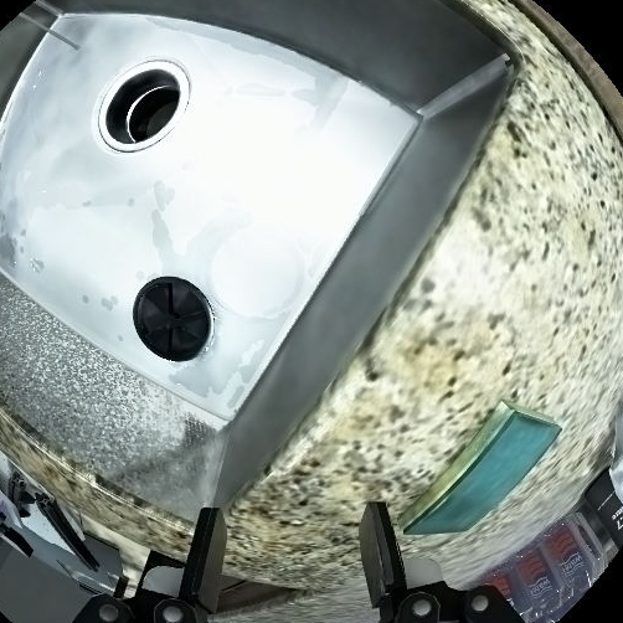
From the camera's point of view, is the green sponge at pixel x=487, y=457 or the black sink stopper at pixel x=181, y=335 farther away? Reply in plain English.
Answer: Between the black sink stopper at pixel x=181, y=335 and the green sponge at pixel x=487, y=457, the greater distance from the camera belongs to the black sink stopper.
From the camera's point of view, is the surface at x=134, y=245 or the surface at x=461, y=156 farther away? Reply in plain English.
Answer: Between the surface at x=461, y=156 and the surface at x=134, y=245, the greater distance from the camera belongs to the surface at x=134, y=245.
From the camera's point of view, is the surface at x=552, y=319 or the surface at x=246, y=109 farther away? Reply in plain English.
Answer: Between the surface at x=246, y=109 and the surface at x=552, y=319, the greater distance from the camera belongs to the surface at x=246, y=109.
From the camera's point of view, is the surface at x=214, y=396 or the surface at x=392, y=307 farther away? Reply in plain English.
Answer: Between the surface at x=392, y=307 and the surface at x=214, y=396, the greater distance from the camera belongs to the surface at x=214, y=396.
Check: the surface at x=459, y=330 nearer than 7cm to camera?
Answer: Nope.
